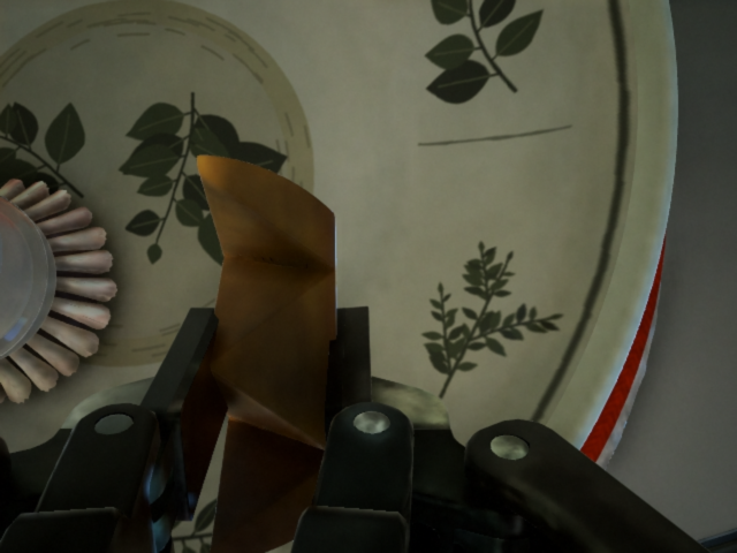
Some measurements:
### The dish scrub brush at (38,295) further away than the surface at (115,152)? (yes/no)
no

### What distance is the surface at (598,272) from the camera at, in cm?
about 17.7 centimetres

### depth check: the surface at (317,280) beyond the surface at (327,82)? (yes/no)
no

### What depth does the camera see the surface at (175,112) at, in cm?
about 24.8 centimetres

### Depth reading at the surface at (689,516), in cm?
about 24.0 centimetres

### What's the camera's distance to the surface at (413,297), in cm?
about 22.3 centimetres

